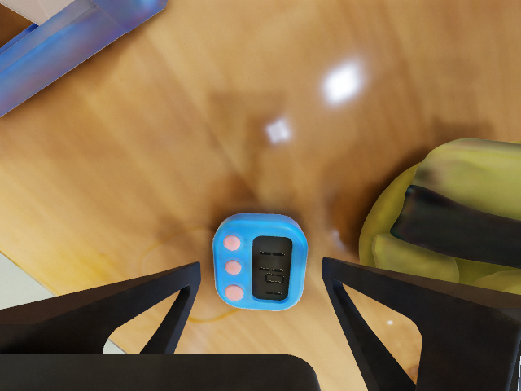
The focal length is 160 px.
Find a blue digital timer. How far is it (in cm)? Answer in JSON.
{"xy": [264, 256], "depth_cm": 10.1}
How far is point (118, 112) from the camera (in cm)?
9.1
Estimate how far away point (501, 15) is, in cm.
8.0
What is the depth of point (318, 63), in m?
0.09
